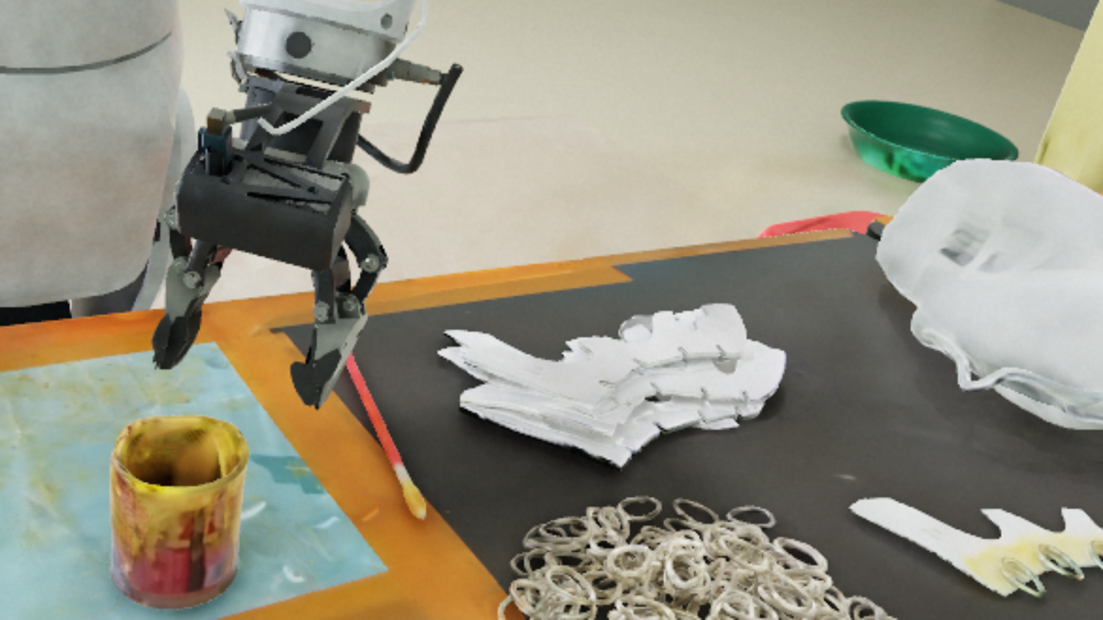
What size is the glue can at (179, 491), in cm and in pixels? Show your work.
Real size ≈ 9.5 cm
Opposite edges: (179, 416), (179, 608)
Size in the image = 608 - 416 = 192 px
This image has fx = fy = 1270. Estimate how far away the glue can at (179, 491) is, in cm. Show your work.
Distance = focal length · real size / size in the image = 1270 · 9.5 / 192 = 62.8 cm
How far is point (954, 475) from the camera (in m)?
0.84
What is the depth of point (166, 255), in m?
1.03
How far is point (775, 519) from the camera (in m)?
0.77
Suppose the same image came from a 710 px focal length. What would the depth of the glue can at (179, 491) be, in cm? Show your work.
Distance = focal length · real size / size in the image = 710 · 9.5 / 192 = 35.1 cm
